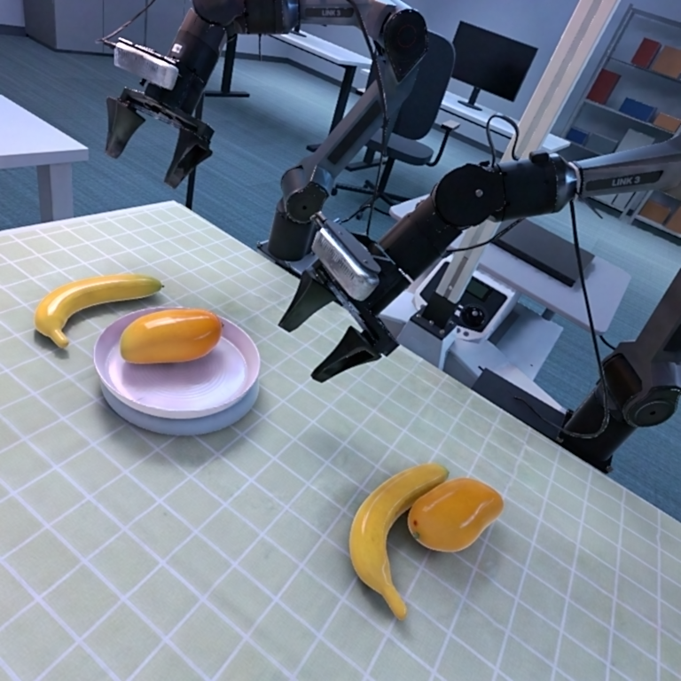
Query: Say the depth of the yellow banana near (429, 476). (in inches)
Result: About 21.2in
Query: how far away is the yellow orange mango near (444, 523) from the camera in this shot
(in inches)
Result: About 18.7in
Query: How far away from the viewer does the spot at pixel (127, 539) sit? (in inches)
Result: About 16.7in
Query: What's the spatial distance between the yellow orange mango near (444, 523) and the spot at pixel (375, 94)? (in inches)
Result: About 24.0in
Query: At what distance from the camera does the spot at pixel (375, 94) appear? (in inches)
Result: About 28.7in
Query: What's the length of the vector from the spot at pixel (518, 494) to the yellow banana near (429, 476)? (in inches)
Result: About 5.6in
